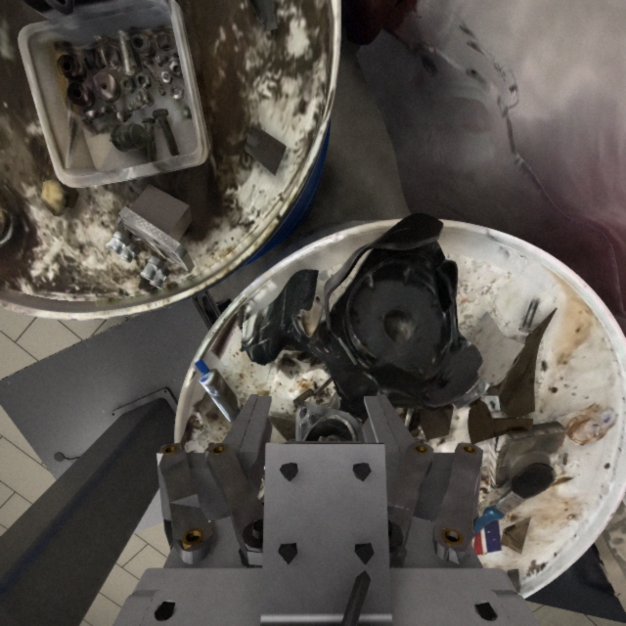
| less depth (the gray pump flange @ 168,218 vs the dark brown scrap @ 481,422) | The gray pump flange. |
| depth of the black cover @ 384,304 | 14.1 inches. |
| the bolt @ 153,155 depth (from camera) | 14.8 inches. |
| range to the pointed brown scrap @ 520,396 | 17.8 inches. |
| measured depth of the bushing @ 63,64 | 13.7 inches. |
